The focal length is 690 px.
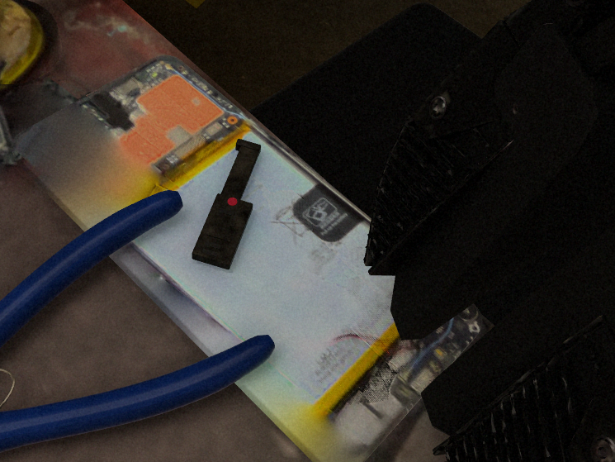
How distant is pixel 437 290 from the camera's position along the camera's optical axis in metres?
0.17

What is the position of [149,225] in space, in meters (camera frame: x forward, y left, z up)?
(0.224, 0.051, 0.002)

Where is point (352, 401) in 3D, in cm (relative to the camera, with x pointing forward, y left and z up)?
(20.8, -1.4, -5.1)

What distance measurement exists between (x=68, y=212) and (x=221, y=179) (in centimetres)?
5.4

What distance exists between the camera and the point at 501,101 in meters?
0.14

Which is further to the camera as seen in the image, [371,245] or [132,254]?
[132,254]

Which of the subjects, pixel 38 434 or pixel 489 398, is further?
pixel 38 434

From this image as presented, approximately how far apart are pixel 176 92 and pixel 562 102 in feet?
0.57

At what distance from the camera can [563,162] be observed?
0.13m

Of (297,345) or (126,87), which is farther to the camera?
(126,87)

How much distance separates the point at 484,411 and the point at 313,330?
0.08 meters

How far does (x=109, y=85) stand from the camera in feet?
0.87

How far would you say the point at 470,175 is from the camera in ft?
0.49

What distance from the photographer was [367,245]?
184 mm

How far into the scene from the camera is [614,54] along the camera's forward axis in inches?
4.79

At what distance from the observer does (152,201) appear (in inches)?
8.77

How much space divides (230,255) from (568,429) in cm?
12.4
